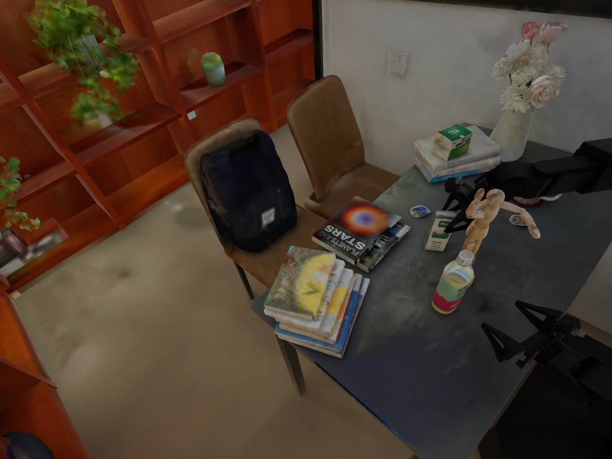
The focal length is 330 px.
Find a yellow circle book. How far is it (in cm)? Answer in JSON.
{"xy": [298, 300], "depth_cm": 80.3}
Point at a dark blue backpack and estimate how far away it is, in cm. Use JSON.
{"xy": [264, 193], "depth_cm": 136.0}
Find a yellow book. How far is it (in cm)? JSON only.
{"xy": [328, 321], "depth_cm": 80.0}
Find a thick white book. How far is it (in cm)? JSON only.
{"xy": [485, 161], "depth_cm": 110.9}
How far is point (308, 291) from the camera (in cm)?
81.4
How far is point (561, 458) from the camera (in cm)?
104.2
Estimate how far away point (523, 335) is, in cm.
78.7
